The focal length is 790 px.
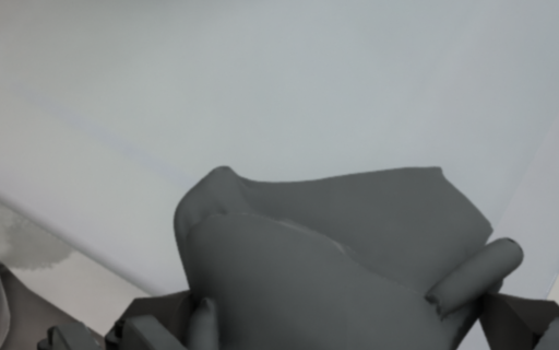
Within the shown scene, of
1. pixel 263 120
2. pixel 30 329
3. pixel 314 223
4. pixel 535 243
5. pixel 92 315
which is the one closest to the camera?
pixel 314 223

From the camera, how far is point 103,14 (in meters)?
0.367

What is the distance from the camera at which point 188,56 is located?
355 millimetres

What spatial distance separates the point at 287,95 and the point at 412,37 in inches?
2.52

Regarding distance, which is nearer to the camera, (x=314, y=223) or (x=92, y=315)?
(x=314, y=223)

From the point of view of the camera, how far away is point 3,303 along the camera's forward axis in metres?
0.561

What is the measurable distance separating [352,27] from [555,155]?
10.7cm

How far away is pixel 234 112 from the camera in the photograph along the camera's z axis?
0.341 meters

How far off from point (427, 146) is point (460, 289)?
129mm

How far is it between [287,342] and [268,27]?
0.202m

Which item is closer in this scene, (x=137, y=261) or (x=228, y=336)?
(x=228, y=336)

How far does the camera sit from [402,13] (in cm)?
36.2

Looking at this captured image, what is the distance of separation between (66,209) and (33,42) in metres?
0.088

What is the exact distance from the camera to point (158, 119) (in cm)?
34.0

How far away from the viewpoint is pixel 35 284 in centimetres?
52.2

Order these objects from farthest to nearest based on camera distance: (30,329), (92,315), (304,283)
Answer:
(30,329) > (92,315) > (304,283)

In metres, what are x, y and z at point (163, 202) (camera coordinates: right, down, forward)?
(-0.047, 0.011, 0.322)

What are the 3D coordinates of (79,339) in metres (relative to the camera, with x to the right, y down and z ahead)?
(-0.036, 0.030, 0.143)

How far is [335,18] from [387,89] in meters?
0.045

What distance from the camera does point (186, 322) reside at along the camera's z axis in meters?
0.200

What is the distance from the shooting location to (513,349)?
18.5 centimetres

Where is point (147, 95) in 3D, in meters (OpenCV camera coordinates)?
(-0.057, -0.035, 0.346)
